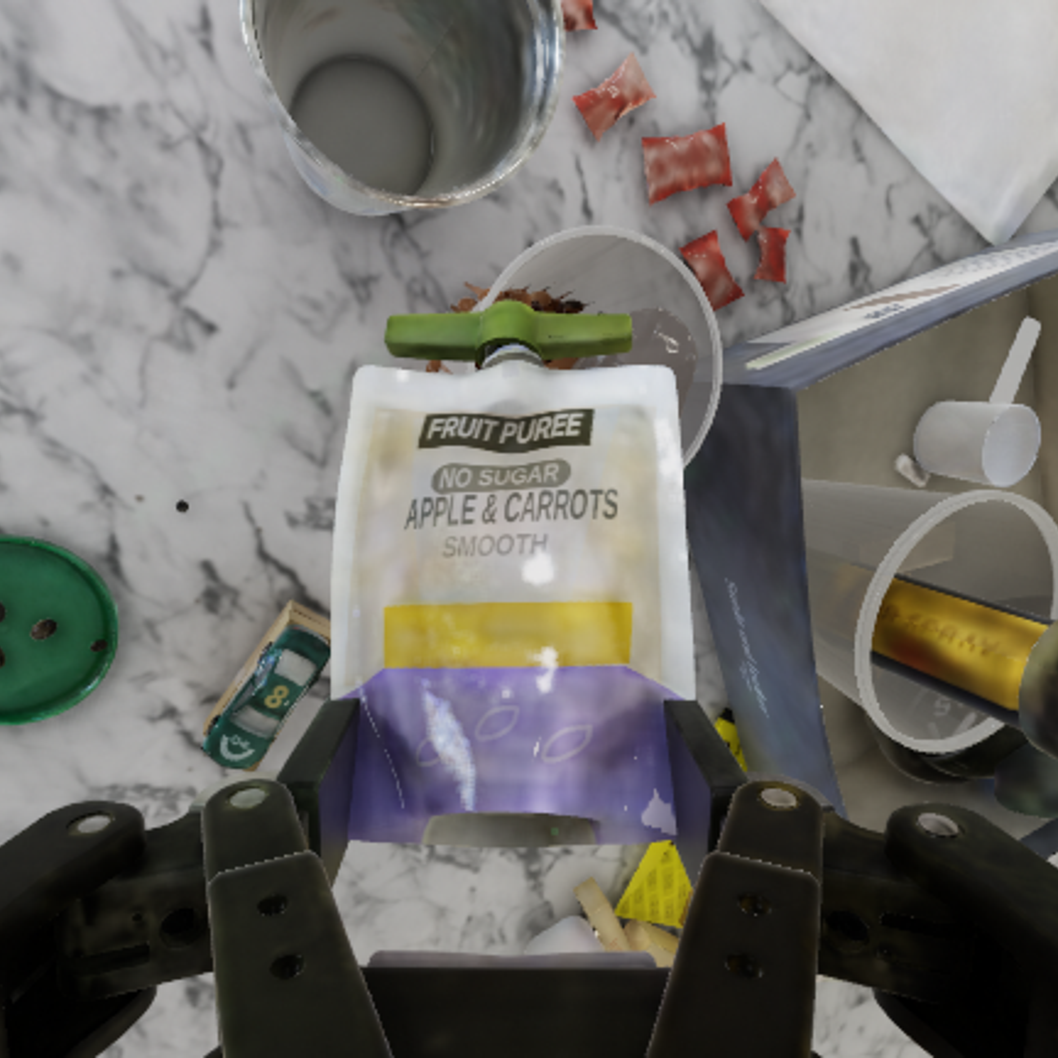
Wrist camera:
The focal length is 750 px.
Ranking the fruit puree package at (581, 606) and the toy car at (304, 662) by depth, the farther comes out as the toy car.
Measured end to end, the fruit puree package at (581, 606) is approximately 11.2 cm.
The fruit puree package at (581, 606) and the green lid at (13, 566) are 29.4 cm apart.
